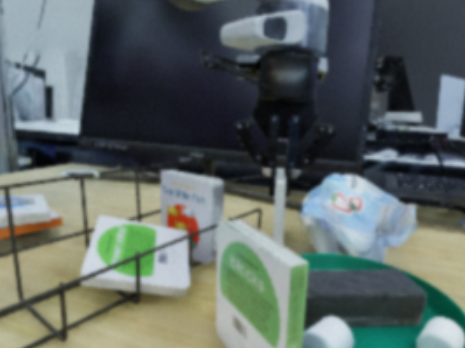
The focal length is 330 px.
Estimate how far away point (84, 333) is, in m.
0.268
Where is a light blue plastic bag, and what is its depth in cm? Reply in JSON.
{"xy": [329, 212], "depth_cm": 43.3}
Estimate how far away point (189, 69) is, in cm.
77.3
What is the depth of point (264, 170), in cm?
43.5
